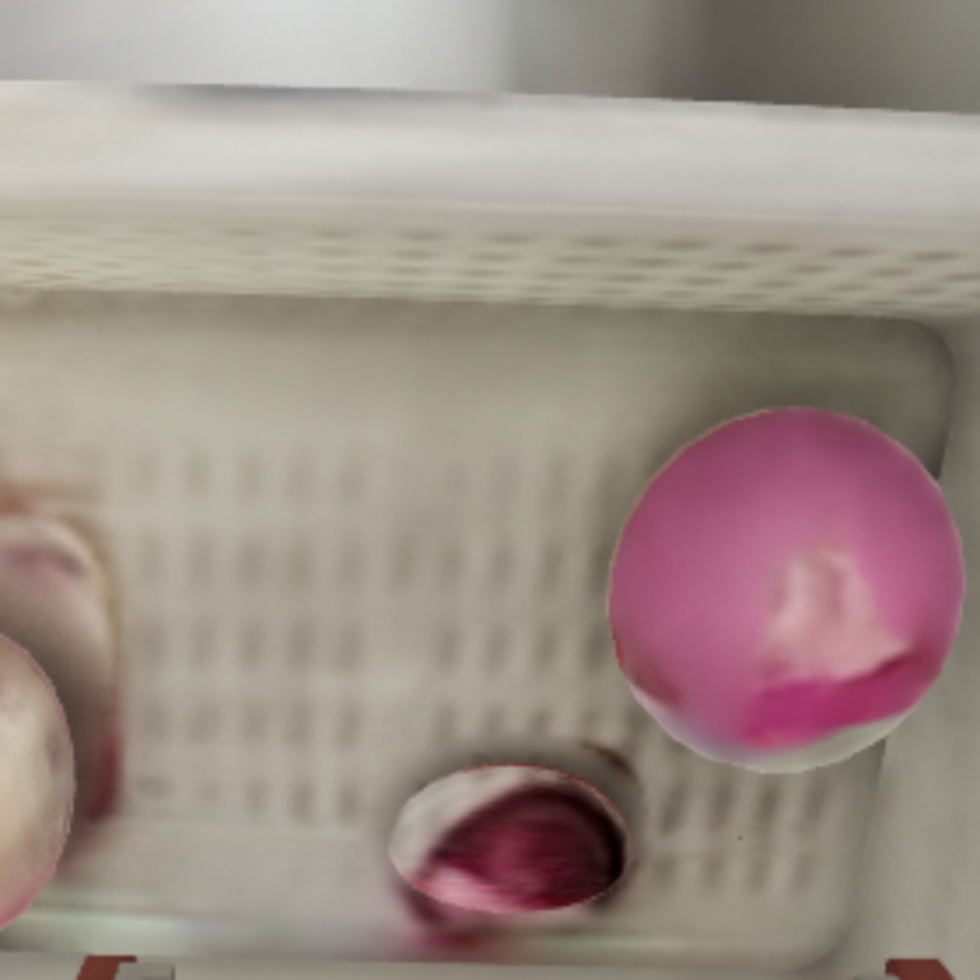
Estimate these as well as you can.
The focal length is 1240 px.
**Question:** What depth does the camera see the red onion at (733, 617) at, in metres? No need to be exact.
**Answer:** 0.16 m

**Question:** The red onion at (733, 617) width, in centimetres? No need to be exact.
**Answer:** 5 cm

